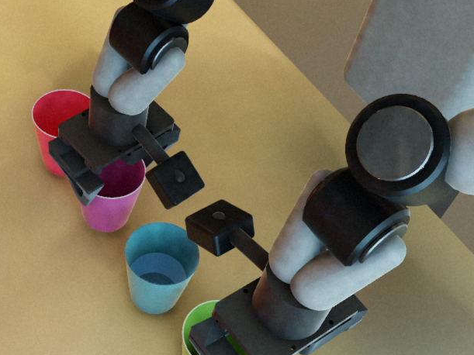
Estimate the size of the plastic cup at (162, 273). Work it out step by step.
Actual span: about 10.1 cm
Endpoints: (162, 222), (162, 312)
Span in the image = 312 - 222 = 90 px
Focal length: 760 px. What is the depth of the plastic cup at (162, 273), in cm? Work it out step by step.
Distance from the camera = focal length * actual span / span in the image = 760 * 10.1 / 90 = 85.3 cm
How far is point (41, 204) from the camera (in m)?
0.91
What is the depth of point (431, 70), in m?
0.81
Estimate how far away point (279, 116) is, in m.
1.05
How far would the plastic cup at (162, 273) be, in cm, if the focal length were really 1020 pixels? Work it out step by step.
Distance from the camera = focal length * actual span / span in the image = 1020 * 10.1 / 90 = 114.5 cm
